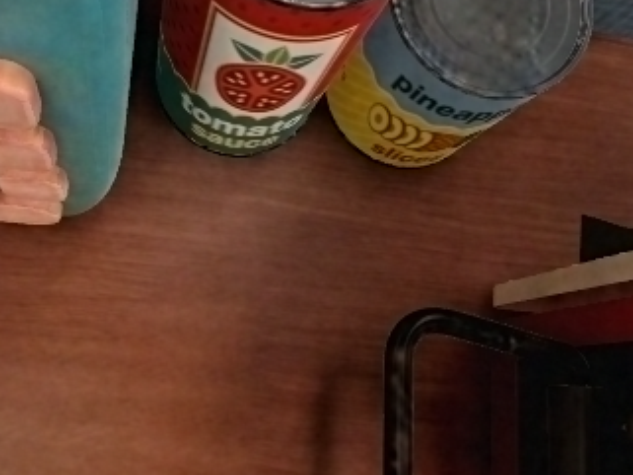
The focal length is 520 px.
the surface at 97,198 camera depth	14.9 centimetres.
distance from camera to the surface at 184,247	18.6 centimetres.
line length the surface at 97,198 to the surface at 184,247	4.4 centimetres.
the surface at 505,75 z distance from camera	18.3 centimetres.
